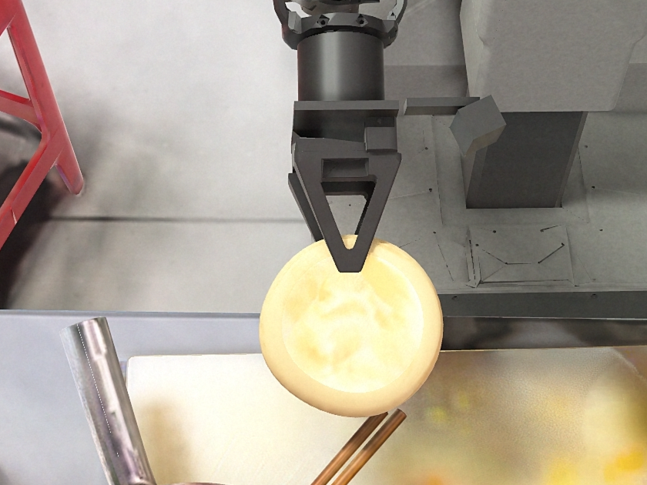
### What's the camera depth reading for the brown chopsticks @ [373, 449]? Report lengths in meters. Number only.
0.92

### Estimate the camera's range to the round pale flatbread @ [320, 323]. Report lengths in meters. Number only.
0.89

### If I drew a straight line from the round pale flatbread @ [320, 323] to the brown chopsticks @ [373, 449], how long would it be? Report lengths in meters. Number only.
0.09

